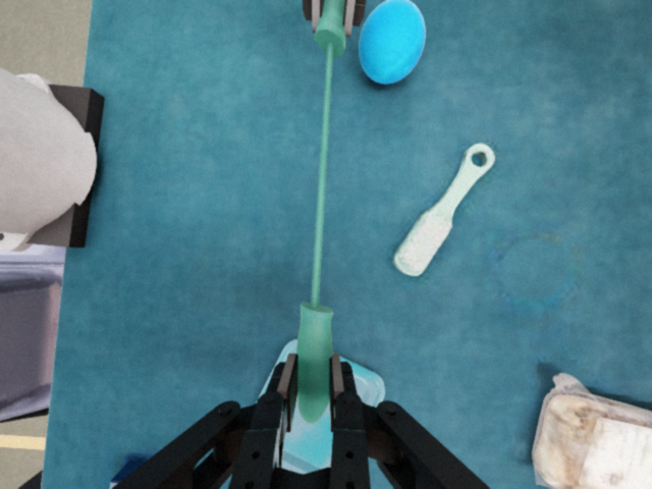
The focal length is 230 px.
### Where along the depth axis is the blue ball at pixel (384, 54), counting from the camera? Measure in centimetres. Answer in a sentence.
From the viewpoint of this photo, the blue ball at pixel (384, 54) is 20.9 centimeters away.

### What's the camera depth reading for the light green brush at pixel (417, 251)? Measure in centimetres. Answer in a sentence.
The light green brush at pixel (417, 251) is at a depth of 22.9 centimeters.

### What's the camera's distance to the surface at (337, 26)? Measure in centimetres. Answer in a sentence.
From the lens, the surface at (337, 26) is about 15.2 centimeters away.

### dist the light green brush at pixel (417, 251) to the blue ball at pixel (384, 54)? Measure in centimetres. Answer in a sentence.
The estimated distance from the blue ball at pixel (384, 54) to the light green brush at pixel (417, 251) is 18.6 centimeters.

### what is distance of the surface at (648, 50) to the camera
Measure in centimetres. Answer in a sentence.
The camera sees the surface at (648, 50) at a depth of 25.9 centimeters.

